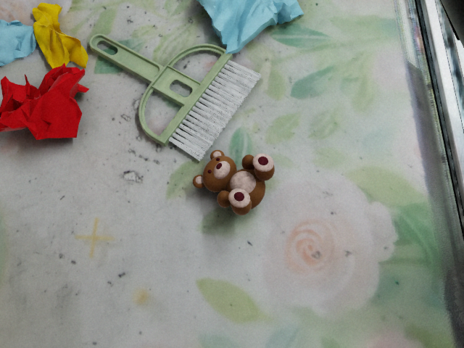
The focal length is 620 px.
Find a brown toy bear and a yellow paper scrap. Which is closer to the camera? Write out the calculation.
Brown toy bear: pixel (241, 182), depth ≈ 47.9 cm
Yellow paper scrap: pixel (48, 17), depth ≈ 59.0 cm
Comparison: 47.9 < 59.0
Closer to the camera: brown toy bear
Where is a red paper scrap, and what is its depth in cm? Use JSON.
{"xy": [27, 101], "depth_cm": 50.9}
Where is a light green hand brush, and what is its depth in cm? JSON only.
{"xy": [127, 62], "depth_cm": 56.2}
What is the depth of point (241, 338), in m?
0.466
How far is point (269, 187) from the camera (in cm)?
51.2
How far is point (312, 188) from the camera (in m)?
0.510
